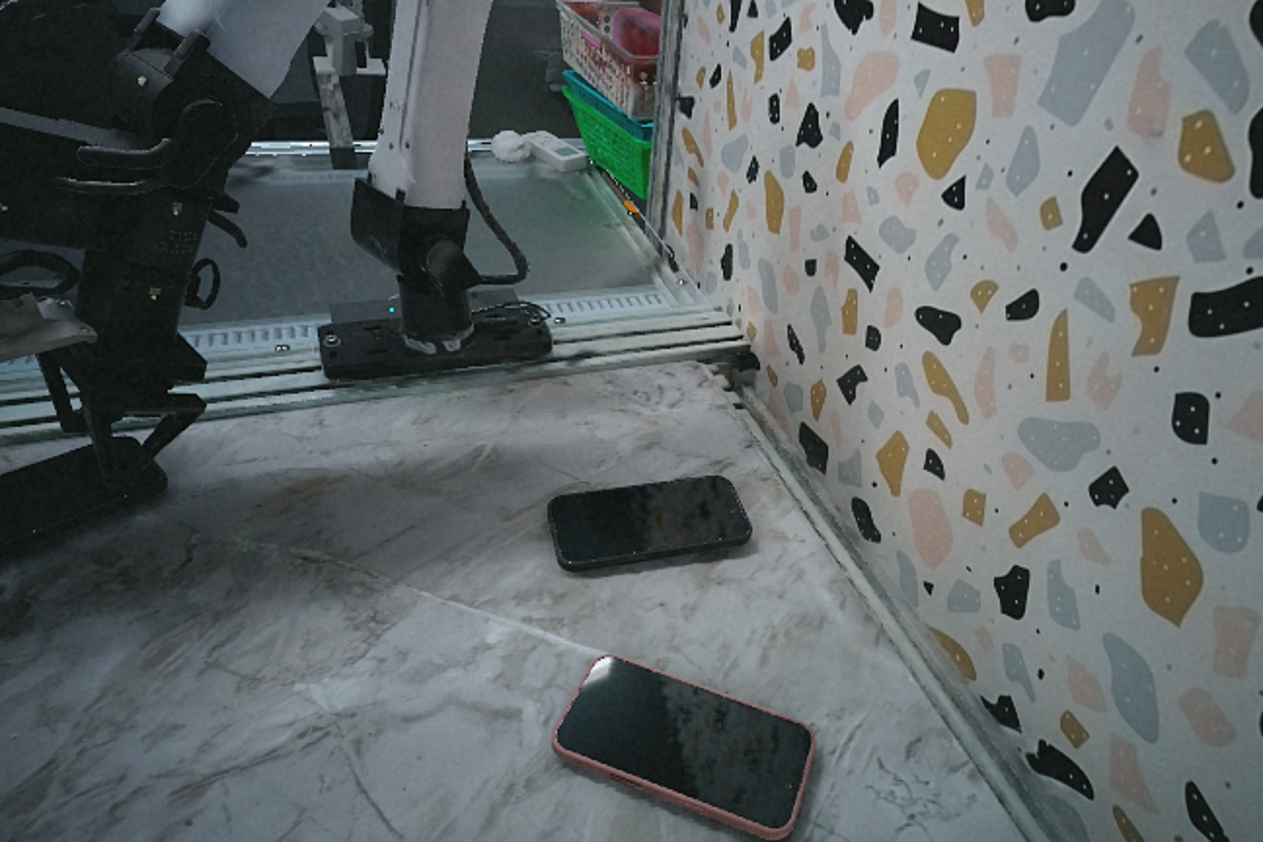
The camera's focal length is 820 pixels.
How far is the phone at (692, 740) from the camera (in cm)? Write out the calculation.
Physical size: about 14.6 cm
Edge pixels: (575, 697), (802, 782)
Size in pixels = sqrt((802 - 575)^2 + (782 - 697)^2) = 242 px
Distance from the camera = focal length * physical size / size in pixels = 820 * 14.6 / 242 = 49.5 cm
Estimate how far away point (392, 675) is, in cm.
50.8
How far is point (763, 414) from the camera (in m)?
0.858
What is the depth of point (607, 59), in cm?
103.7
